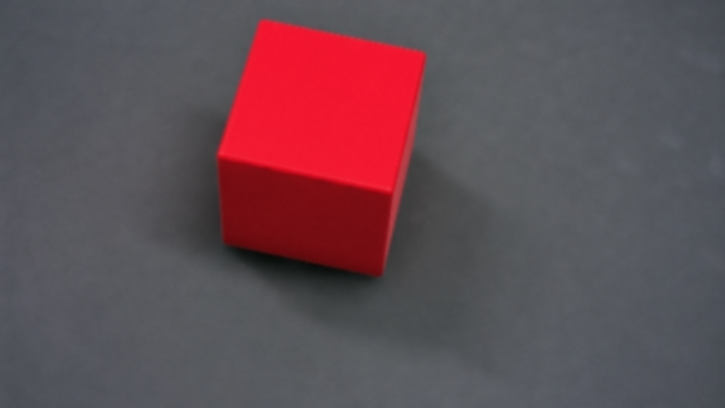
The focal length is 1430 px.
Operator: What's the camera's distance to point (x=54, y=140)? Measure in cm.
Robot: 33.1 cm
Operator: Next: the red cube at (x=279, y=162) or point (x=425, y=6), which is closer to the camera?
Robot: the red cube at (x=279, y=162)
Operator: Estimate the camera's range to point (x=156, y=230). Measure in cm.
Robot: 32.1 cm
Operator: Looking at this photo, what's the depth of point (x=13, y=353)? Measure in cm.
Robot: 30.4 cm
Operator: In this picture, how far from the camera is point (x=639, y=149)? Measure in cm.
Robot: 33.9 cm
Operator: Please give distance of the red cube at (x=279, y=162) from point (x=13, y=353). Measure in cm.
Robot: 7.2 cm
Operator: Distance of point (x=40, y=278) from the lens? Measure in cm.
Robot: 31.3 cm
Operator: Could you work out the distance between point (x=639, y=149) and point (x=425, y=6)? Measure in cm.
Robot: 6.4 cm
